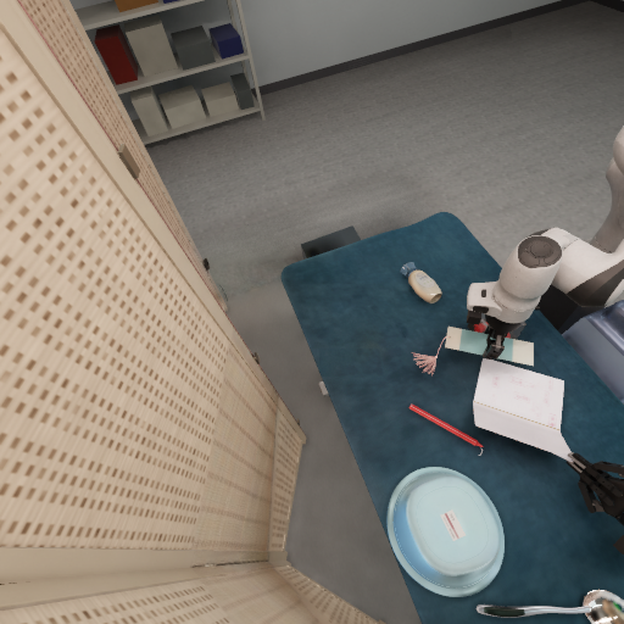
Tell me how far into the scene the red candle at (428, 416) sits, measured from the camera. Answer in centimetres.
Looks like 96.2 centimetres.
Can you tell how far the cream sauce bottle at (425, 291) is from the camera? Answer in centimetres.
The depth is 115.0 centimetres.
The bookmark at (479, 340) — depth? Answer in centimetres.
Close to 94.4 centimetres.
